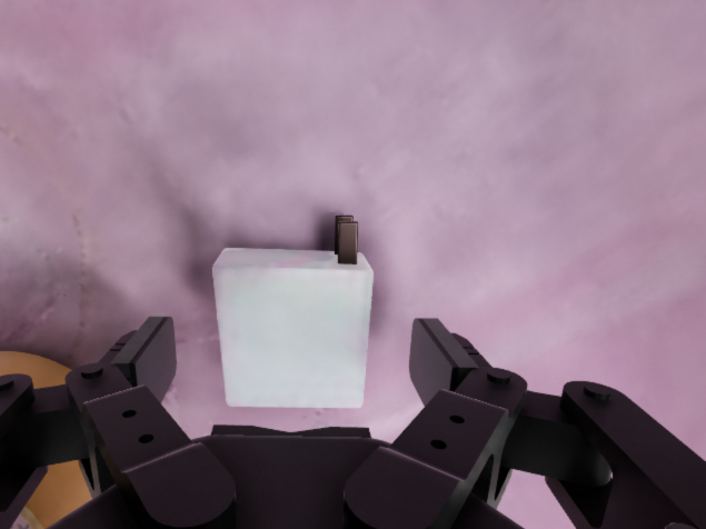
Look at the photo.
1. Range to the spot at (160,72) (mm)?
144 mm
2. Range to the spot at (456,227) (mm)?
171 mm
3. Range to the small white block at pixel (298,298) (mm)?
142 mm
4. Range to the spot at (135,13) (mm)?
139 mm
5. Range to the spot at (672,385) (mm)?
199 mm
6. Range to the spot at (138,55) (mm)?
142 mm
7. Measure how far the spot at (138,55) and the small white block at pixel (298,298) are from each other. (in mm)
95 mm
